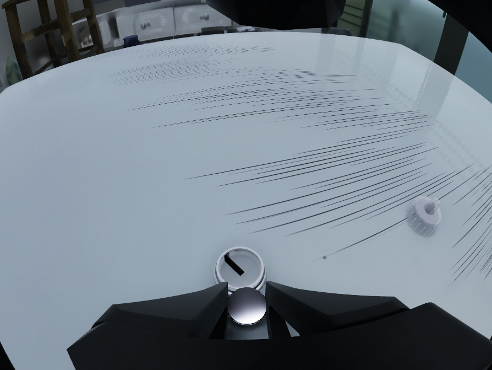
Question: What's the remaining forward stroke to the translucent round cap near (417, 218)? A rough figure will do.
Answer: Approx. 3 centimeters

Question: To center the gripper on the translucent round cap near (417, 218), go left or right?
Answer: Right

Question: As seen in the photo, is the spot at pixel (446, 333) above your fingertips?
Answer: No

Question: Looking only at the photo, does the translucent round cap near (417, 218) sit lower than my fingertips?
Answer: No

